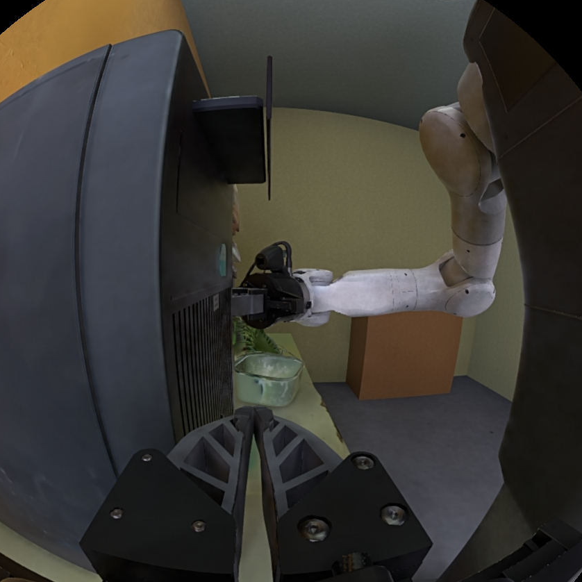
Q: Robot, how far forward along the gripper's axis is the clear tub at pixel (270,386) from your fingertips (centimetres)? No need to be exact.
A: 37 cm.
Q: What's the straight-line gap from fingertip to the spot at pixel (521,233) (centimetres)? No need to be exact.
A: 21 cm.
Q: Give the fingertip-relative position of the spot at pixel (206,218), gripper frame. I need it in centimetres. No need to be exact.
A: Left 3 cm, up 10 cm, forward 5 cm.
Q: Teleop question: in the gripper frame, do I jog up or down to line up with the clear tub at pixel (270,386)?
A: Down.
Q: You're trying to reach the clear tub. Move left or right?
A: Right.
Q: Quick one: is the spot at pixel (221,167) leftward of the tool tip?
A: Yes.
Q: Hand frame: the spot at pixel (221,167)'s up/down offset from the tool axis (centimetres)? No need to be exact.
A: Up 15 cm.
